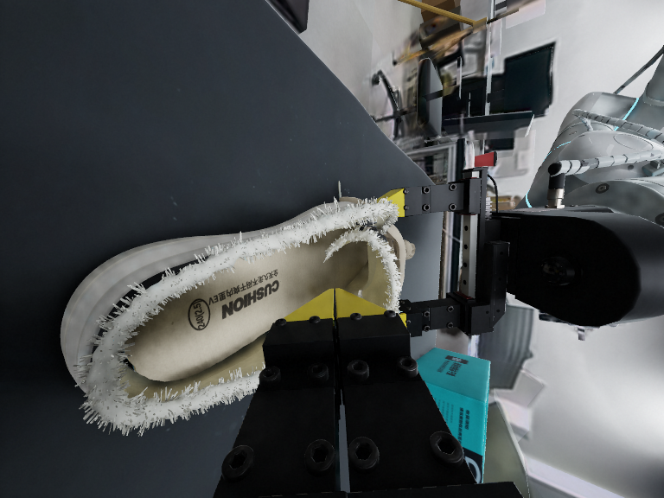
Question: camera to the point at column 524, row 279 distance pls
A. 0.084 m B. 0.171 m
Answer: B

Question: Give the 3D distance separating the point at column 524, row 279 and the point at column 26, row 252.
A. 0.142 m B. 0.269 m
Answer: B

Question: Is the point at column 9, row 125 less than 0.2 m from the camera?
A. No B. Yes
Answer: B

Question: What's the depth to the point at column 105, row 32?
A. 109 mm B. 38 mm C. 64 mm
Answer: A

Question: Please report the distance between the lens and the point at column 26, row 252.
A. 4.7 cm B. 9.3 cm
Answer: B

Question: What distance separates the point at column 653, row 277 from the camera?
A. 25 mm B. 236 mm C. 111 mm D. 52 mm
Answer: C

